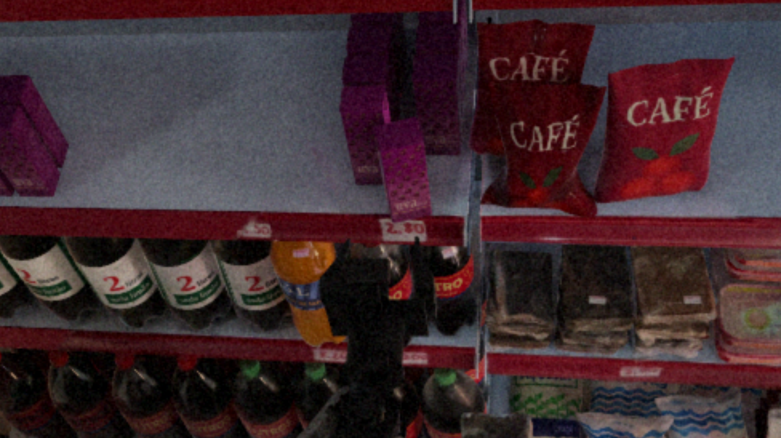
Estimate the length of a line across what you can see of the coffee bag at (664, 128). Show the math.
Physical span ≈ 11.3 cm
Edges: (606, 121), (713, 135)
Span in the image = √((713 - 606)² + (135 - 121)²) = 108 px
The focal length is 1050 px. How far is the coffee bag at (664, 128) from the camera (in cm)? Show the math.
Distance = focal length × physical span / span in the image = 1050 × 11.3 / 108 = 109.9 cm
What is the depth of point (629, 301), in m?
1.37
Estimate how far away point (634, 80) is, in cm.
106.7
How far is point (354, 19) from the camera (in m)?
1.21
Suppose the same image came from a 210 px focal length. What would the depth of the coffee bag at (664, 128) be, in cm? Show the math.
Distance = focal length × physical span / span in the image = 210 × 11.3 / 108 = 22.0 cm
